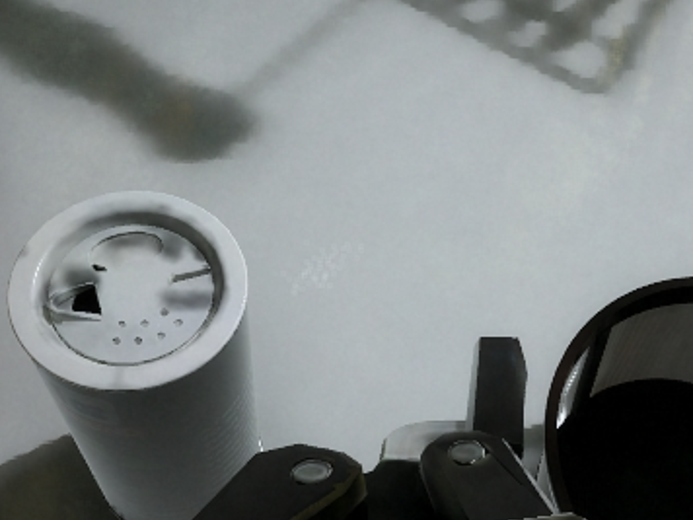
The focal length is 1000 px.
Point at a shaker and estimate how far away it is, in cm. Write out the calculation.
Position in the image: (143, 316)
Edge pixels: (56, 407), (247, 304)
Apparent size = sqrt((247 - 56)**2 + (407 - 304)**2) = 217 px
Physical size ~ 4.0 cm
Distance from the camera = focal length * physical size / apparent size = 1000 * 4.0 / 217 = 18.4 cm
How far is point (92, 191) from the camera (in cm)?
28.3
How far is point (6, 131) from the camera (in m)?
0.288
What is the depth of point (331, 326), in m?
0.275
